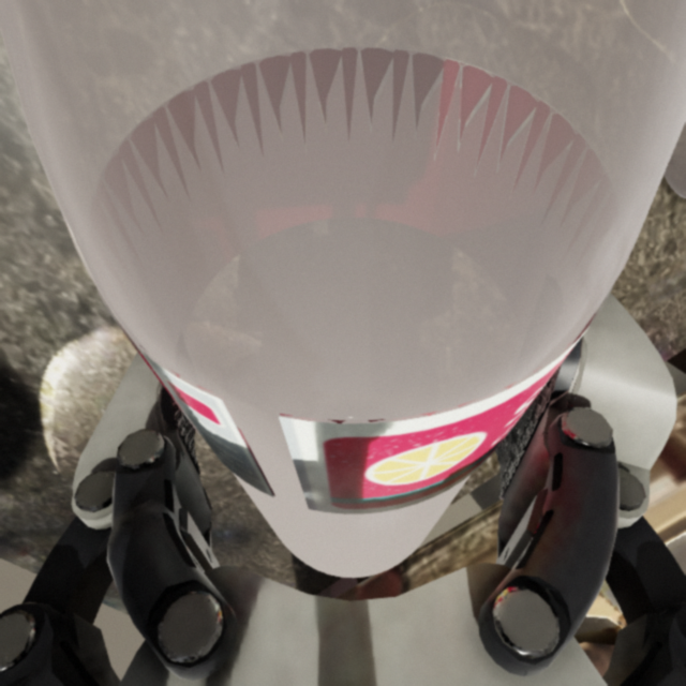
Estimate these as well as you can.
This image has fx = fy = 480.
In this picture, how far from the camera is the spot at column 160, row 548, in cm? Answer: 6.6 centimeters
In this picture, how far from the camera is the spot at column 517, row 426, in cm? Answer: 11.8 centimeters
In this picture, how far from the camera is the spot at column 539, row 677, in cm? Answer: 6.1 centimeters
